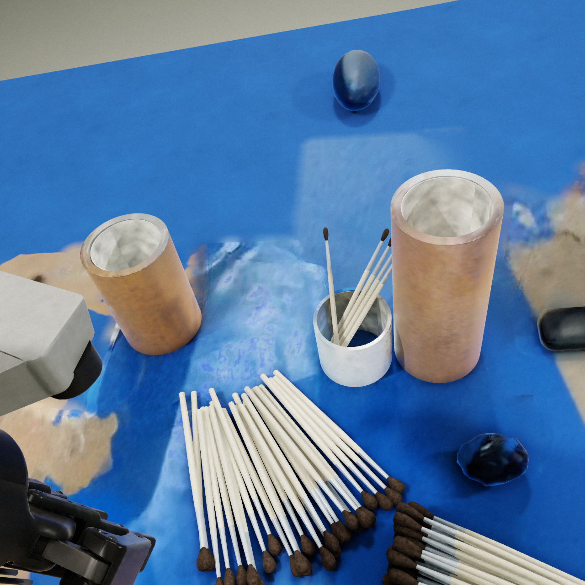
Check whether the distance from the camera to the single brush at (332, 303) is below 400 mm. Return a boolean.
false
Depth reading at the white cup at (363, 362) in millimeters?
631 mm or so.
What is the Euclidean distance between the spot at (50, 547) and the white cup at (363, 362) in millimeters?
Straight line: 404 mm.
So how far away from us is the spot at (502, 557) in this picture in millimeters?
It's roughly 507 mm from the lens.
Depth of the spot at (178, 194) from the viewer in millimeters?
Maybe 926 mm.
